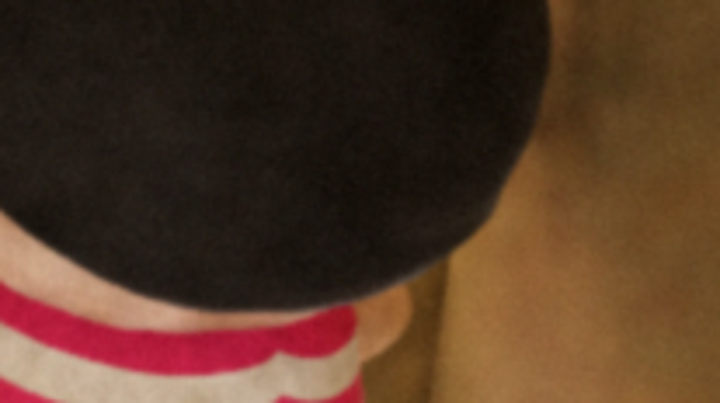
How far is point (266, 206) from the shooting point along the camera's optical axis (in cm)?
10.6

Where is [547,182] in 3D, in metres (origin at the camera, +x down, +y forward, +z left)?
(-0.004, 0.171, -0.031)

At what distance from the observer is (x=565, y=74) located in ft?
0.546

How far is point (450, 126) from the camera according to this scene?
0.378 ft

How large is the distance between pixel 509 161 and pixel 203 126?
0.052 metres

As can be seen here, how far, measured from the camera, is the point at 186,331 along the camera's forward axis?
0.423 feet

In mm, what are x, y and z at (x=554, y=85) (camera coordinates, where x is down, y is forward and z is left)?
(-20, 170, -32)

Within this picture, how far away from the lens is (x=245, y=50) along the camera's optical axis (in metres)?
0.097

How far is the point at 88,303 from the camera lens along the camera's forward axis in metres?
0.118

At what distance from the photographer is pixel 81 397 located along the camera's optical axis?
0.123 metres

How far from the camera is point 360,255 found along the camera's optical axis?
122mm

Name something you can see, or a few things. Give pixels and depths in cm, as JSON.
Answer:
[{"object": "plush doll", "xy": [158, 394], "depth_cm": 12.5}]
